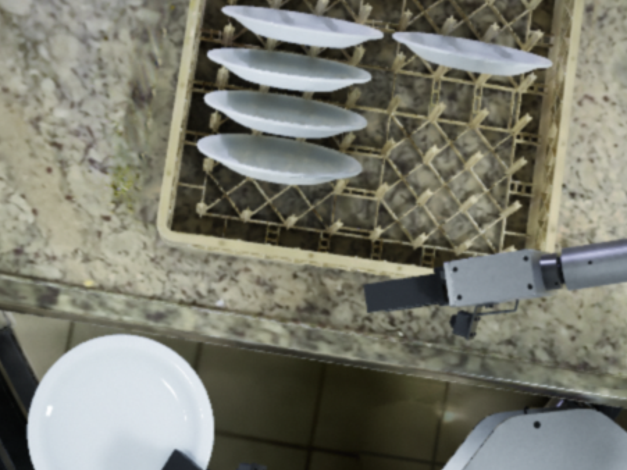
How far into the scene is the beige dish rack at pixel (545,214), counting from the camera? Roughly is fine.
167 centimeters
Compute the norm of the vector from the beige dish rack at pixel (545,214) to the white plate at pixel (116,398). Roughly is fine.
61 centimeters
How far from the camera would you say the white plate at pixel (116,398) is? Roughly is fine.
141 centimeters
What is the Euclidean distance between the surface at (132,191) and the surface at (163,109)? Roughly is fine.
12 centimeters
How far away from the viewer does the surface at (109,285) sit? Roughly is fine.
168 centimeters
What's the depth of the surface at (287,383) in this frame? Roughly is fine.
252 centimeters
